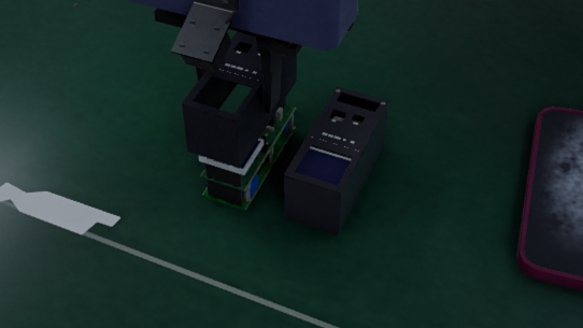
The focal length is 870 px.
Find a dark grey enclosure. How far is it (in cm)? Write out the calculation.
Location: (308, 201)
Opposite edges: (301, 223), (367, 94)
Span in the image = √((367 − 301)² + (223 − 94)²) = 145 px
Real span ≈ 10.5 cm
Distance from the camera = focal length × real span / span in the image = 870 × 10.5 / 145 = 63.0 cm
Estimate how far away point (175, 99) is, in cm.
69.2
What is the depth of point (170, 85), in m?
0.70
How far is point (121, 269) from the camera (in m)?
0.57
